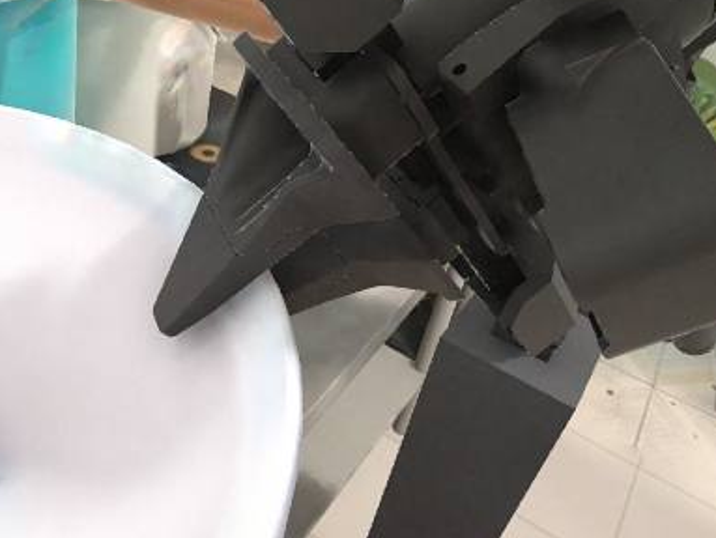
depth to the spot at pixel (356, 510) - 53 inches
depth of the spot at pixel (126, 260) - 8 inches
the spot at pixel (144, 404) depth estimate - 7 inches
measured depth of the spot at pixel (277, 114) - 7 inches
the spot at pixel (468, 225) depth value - 8 inches
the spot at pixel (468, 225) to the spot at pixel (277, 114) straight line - 3 inches
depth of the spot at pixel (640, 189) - 5 inches
